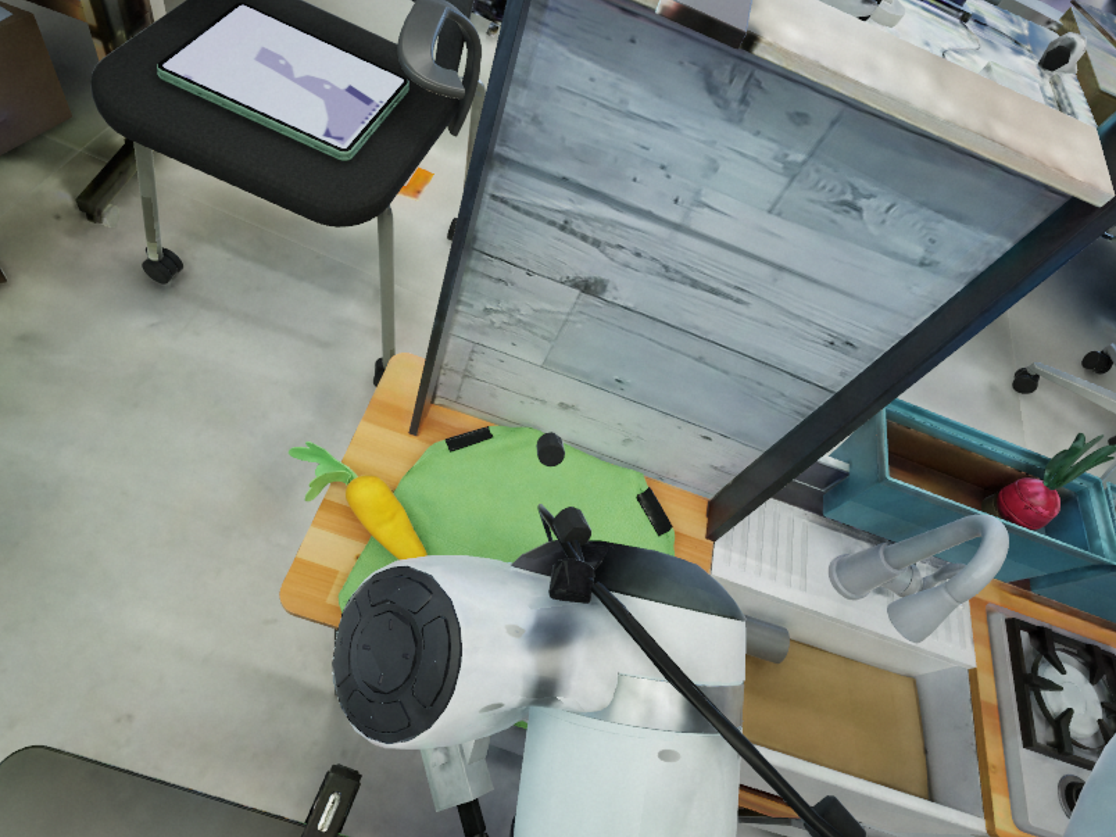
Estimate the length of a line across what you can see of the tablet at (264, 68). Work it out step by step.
Real span ≈ 30.3 cm
Edge pixels: (193, 36), (381, 122)
Span in pixels = √((381 - 193)² + (122 - 36)²) = 207 px
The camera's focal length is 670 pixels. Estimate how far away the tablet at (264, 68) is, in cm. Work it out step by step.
Distance = focal length · real span / span in pixels = 670 · 30.3 / 207 = 98.1 cm
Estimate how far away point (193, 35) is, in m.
1.022
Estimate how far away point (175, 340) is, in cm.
128.3
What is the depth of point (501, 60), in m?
0.362
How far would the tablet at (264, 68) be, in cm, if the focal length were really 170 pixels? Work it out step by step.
Distance = focal length · real span / span in pixels = 170 · 30.3 / 207 = 24.9 cm
